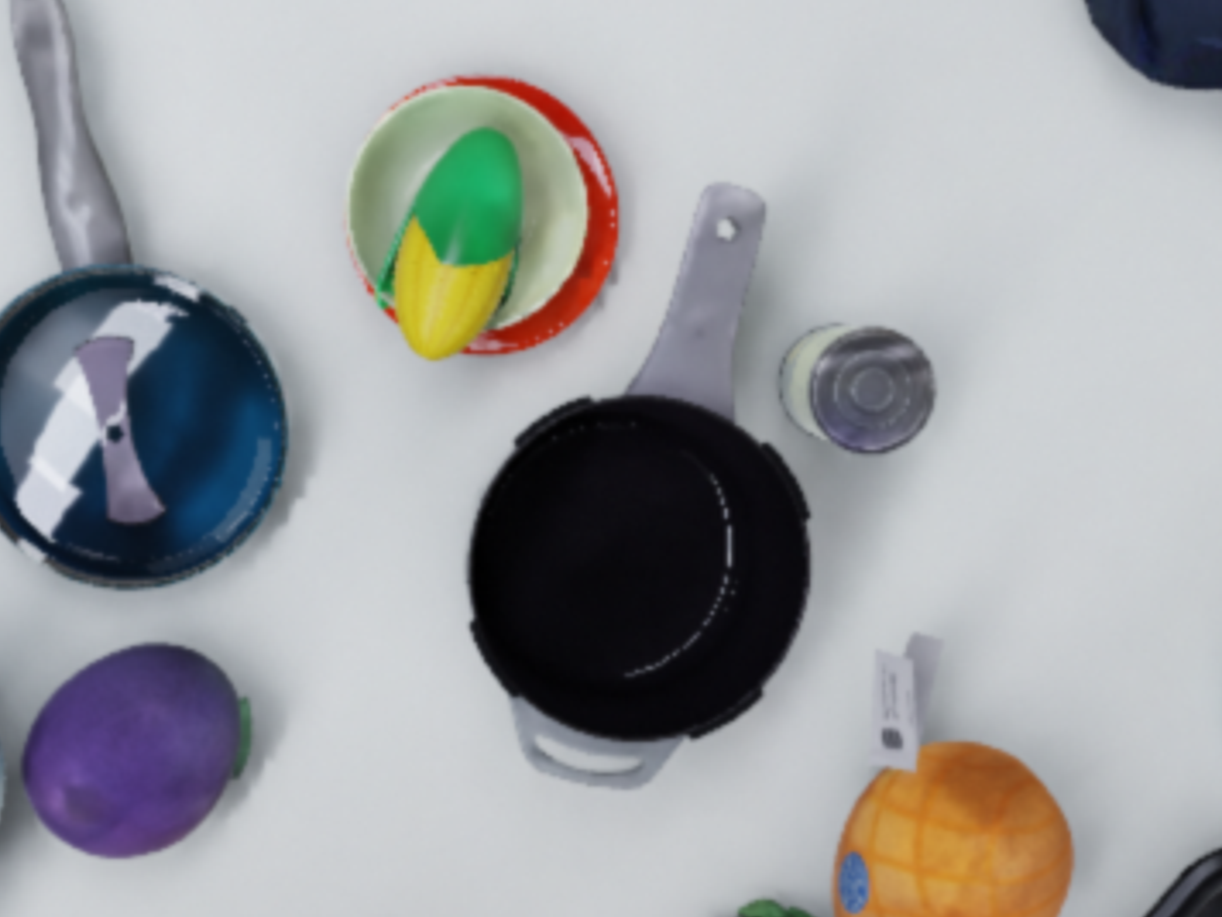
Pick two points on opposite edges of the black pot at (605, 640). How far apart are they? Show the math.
Physical size: about 10.7 cm
Opposite edges: (467, 516), (788, 469)
Size in pixels = sqrt((788 - 467)^2 + (516 - 469)^2) = 324 px
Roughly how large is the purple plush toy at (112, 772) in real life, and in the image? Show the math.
Physical size: about 8.2 cm
Opposite edges: (51, 834), (219, 666)
Size in pixels = sqrt((219 - 51)^2 + (834 - 666)^2) = 238 px
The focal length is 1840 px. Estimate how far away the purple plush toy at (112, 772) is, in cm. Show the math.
Depth = focal length * physical size / size in pixels = 1840 * 8.2 / 238 = 63.4 cm
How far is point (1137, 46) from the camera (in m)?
0.640
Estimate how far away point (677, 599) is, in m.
0.683
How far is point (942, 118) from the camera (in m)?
0.668
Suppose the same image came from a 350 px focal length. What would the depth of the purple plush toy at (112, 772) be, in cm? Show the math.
Depth = focal length * physical size / size in pixels = 350 * 8.2 / 238 = 12.1 cm
